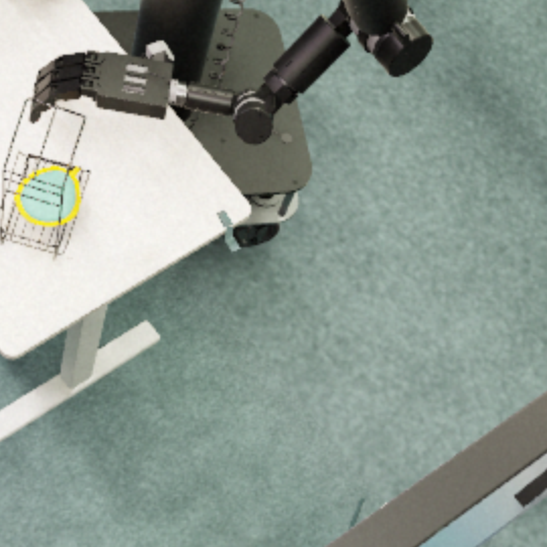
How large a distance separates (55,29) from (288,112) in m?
0.684

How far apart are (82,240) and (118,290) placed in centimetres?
12.7

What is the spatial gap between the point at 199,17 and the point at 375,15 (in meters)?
0.662

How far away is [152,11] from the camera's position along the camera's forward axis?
2.764m

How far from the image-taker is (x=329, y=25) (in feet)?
7.675

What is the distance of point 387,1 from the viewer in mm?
2153

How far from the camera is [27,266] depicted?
2.478m

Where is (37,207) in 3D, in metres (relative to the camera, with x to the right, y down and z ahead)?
(-0.448, -0.123, 2.472)

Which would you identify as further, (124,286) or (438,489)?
(124,286)

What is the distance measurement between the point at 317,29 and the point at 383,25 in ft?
0.562

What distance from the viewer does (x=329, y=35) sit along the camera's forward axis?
234.0cm

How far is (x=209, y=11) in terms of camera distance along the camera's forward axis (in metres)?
2.750

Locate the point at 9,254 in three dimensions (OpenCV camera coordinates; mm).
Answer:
(-506, -35, 2482)

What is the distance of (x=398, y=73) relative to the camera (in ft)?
7.626

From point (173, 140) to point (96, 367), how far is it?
74.5 centimetres

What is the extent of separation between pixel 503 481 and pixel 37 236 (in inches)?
65.58

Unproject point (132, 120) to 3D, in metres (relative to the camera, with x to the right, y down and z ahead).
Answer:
(-0.288, -0.310, 2.683)

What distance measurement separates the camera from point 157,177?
2.633 m

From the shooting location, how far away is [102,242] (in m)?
2.538
